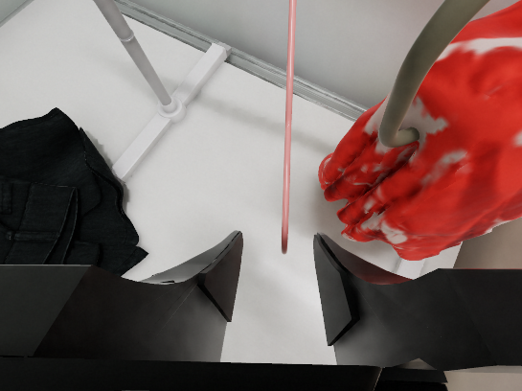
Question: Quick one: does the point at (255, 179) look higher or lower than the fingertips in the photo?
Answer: Higher.

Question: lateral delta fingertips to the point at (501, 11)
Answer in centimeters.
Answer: 10.1 centimeters to the right.

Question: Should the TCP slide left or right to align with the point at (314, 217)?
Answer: Right.

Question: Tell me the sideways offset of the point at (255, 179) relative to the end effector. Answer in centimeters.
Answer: 4.7 centimeters to the left.

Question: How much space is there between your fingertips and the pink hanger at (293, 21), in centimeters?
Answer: Approx. 10.6 centimeters.

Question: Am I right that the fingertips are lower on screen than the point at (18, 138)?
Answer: Yes.

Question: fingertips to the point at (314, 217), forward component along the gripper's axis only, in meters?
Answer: Approx. 0.164 meters.

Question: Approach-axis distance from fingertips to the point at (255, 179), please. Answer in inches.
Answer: Approx. 9.1 inches.

